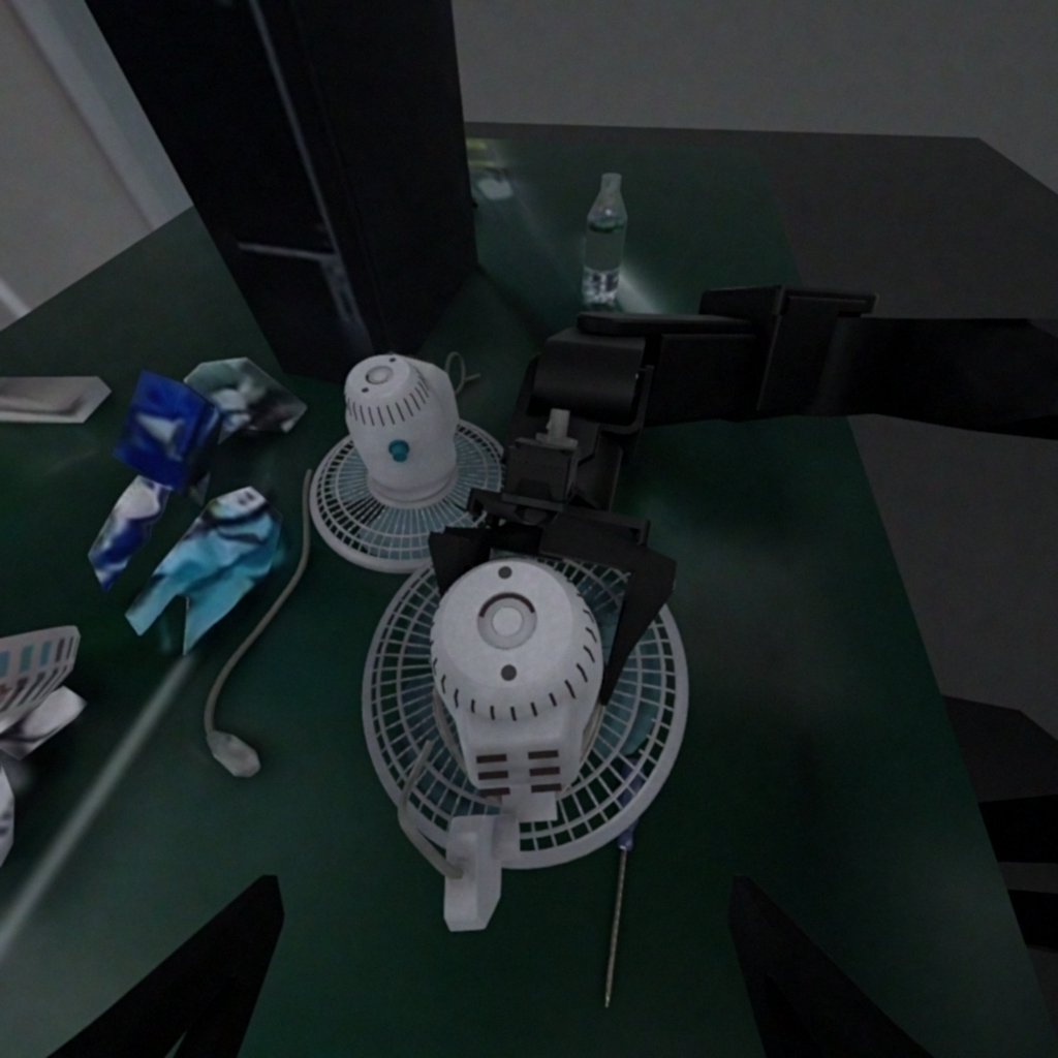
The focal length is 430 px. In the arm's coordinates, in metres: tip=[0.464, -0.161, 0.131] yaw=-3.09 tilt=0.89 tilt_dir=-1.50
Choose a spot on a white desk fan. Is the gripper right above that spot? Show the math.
White desk fan: pixel (517, 719)
Where the gripper would land: (525, 866)
Error right in the picture ≈ 0.000 m
Error up in the picture ≈ 0.050 m
Picture right, in the arm's axes = (cos(yaw), sin(yaw)) = (cos(-3.09), sin(-3.09)) = (-0.999, -0.052)
Picture up, in the arm's axes = (-sin(yaw), cos(yaw)) = (0.052, -0.999)
Move = error right × picture right + error up × picture up = 0.000 × (-0.999, -0.052) + 0.050 × (0.052, -0.999) = (0.003, -0.050) m
New position = tip + move = (0.464, -0.161) + (0.003, -0.050) = (0.467, -0.211) m
Length of the move = √(0.003² + (-0.050)²) = 0.050 m
Lined up (within 0.02 m)? 0.050 ≥ 0.02, so no
